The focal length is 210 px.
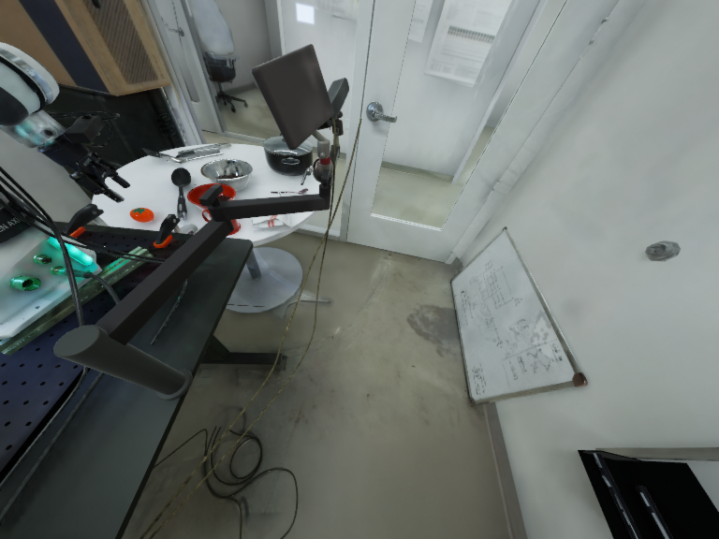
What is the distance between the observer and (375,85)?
3.503ft

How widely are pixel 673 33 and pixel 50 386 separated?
5.953 ft

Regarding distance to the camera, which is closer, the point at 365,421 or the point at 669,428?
the point at 669,428

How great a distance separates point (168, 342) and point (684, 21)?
1.688m

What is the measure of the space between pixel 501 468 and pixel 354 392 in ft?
2.491

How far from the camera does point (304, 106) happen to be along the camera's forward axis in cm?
32.7

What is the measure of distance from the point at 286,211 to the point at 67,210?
2083mm

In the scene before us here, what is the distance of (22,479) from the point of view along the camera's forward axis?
272 millimetres

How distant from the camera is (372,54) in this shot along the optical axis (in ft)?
3.242

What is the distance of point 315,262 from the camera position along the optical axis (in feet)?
5.540

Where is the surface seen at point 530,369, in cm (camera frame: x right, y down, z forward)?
(74.3, 43.3, 90.5)

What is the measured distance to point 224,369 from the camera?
1114 mm

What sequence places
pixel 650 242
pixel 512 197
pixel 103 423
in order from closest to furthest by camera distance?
pixel 103 423, pixel 650 242, pixel 512 197

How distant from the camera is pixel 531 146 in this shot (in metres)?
1.153

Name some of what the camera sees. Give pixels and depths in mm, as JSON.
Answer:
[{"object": "silver bowl", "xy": [211, 167], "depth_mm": 928}, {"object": "black spoon", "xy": [184, 181], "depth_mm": 923}, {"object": "black pot", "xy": [293, 167], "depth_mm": 1046}, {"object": "whiteboard", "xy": [523, 340], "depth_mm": 975}]

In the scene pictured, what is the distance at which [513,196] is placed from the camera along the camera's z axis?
129.3 centimetres

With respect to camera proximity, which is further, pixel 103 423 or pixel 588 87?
pixel 588 87

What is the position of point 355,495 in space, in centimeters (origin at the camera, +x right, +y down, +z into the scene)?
(-1.8, 95.4, 87.8)
